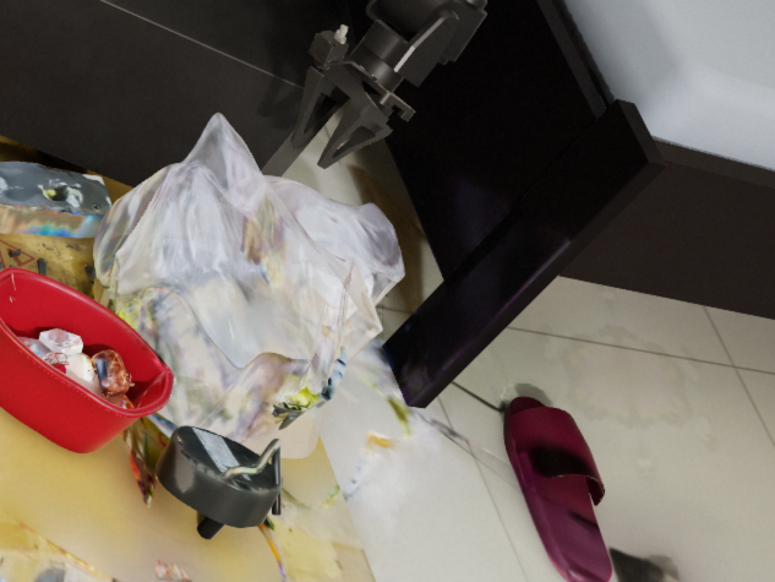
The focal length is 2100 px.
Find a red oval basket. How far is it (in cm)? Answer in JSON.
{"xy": [38, 403], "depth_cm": 199.2}
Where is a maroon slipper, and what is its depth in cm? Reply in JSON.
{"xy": [549, 457], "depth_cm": 238.4}
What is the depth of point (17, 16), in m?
2.113
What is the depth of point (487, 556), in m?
2.286
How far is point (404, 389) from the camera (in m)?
2.389
